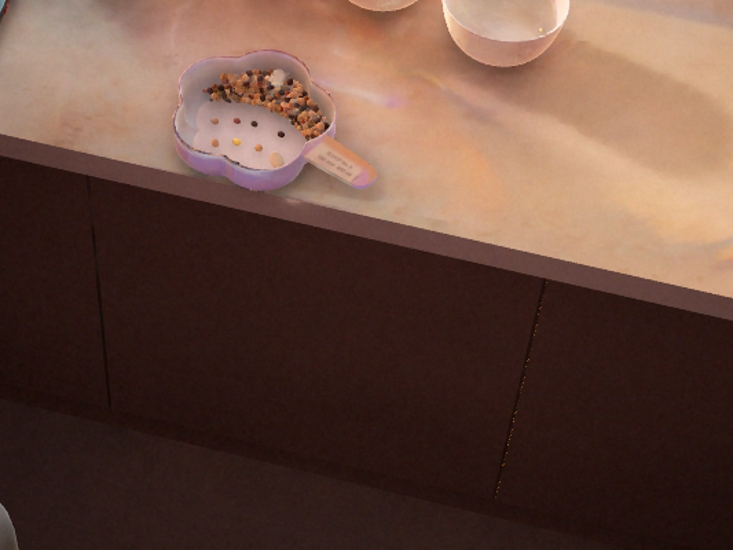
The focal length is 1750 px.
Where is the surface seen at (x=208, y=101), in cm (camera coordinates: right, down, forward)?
(-14.4, -15.8, 159.0)

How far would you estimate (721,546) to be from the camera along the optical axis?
2.092 m

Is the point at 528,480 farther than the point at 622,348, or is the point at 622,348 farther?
the point at 528,480

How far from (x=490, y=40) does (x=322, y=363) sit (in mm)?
540

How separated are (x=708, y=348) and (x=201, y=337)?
579 mm

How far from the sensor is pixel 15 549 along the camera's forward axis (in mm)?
731

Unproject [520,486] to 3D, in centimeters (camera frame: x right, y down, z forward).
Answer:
(18.4, 25.2, 209.3)

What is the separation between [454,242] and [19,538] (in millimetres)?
867

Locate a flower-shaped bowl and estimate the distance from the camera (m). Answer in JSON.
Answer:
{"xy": [257, 171], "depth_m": 1.495}

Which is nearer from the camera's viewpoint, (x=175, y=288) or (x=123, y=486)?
(x=175, y=288)

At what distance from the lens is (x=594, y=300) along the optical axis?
1.790m

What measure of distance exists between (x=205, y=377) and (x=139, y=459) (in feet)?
0.681

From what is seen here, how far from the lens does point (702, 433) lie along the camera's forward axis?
1925mm

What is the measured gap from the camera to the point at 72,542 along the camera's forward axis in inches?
84.19

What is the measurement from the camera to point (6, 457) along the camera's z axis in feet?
7.238

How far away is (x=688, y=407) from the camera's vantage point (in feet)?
6.214

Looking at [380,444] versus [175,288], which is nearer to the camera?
[175,288]

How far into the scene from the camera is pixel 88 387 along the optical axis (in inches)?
84.63
